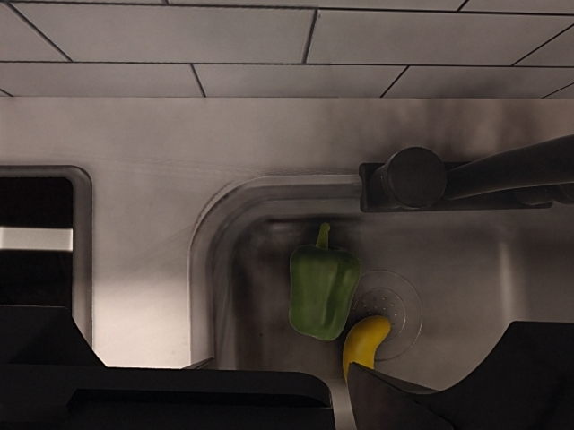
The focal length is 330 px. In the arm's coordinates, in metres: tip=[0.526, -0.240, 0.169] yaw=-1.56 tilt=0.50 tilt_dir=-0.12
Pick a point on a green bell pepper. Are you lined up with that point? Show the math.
Green bell pepper: at (311, 312)
Spot straight below the gripper: (274, 320)
Offset right in the picture ≈ 0.020 m
Offset up in the picture ≈ 0.015 m
Picture right, in the arm's axes = (cos(yaw), sin(yaw)) = (cos(-1.56), sin(-1.56)) = (0.011, -1.000)
Picture up, in the arm's axes = (-sin(yaw), cos(yaw)) = (1.000, 0.011)
Move = offset right × picture right + offset up × picture up = 0.020 × (0.011, -1.000) + 0.015 × (1.000, 0.011) = (0.015, -0.020) m
Goal = tip + move = (0.526, -0.240) + (0.015, -0.020) = (0.541, -0.260) m
Length of the move = √(0.015² + (-0.020)²) = 0.025 m
Lined up (within 0.02 m)? 0.025 ≥ 0.02, so no
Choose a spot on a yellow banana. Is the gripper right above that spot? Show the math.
Yellow banana: at (360, 347)
Spot straight below the gripper: (274, 320)
Offset right in the picture ≈ 0.056 m
Offset up in the picture ≈ -0.012 m
Picture right, in the arm's axes = (cos(yaw), sin(yaw)) = (cos(-1.56), sin(-1.56)) = (0.011, -1.000)
Picture up, in the arm's axes = (-sin(yaw), cos(yaw)) = (1.000, 0.011)
Move = offset right × picture right + offset up × picture up = 0.056 × (0.011, -1.000) + (-0.012) × (1.000, 0.011) = (-0.011, -0.056) m
Goal = tip + move = (0.526, -0.240) + (-0.011, -0.056) = (0.515, -0.296) m
Length of the move = √((-0.011)² + (-0.056)²) = 0.057 m
Lined up (within 0.02 m)? 0.057 ≥ 0.02, so no
